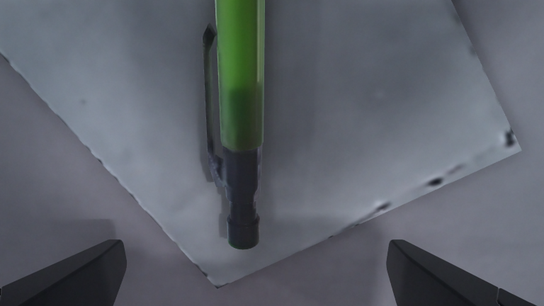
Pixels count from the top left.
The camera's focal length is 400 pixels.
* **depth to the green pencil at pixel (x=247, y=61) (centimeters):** 10.2
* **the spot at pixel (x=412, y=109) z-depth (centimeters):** 11.9
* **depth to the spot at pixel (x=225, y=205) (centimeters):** 13.3
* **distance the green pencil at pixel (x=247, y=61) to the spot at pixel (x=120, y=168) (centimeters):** 5.7
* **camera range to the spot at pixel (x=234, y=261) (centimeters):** 14.4
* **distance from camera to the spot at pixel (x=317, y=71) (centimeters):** 11.4
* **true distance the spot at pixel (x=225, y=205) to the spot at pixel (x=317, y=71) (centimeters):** 5.3
